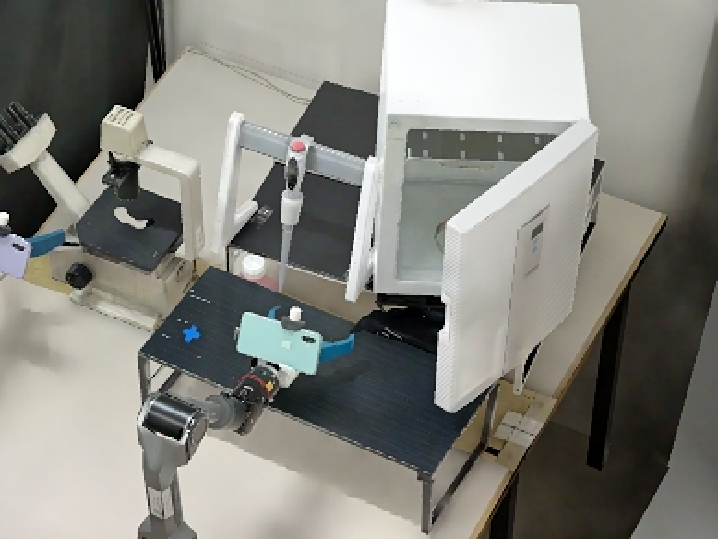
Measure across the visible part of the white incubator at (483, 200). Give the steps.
True span ≈ 69.3 cm
Opposite edges: (477, 396), (491, 2)
Apparent span = sqrt((491 - 477)^2 + (396 - 2)^2) = 394 px
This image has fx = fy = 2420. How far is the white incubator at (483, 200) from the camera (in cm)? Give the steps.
Depth = focal length * true span / apparent span = 2420 * 69.3 / 394 = 425.6 cm
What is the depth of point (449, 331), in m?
3.99
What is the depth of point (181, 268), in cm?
452.9
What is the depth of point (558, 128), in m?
4.04
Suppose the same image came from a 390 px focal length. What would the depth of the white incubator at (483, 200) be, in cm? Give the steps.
Depth = focal length * true span / apparent span = 390 * 69.3 / 394 = 68.6 cm
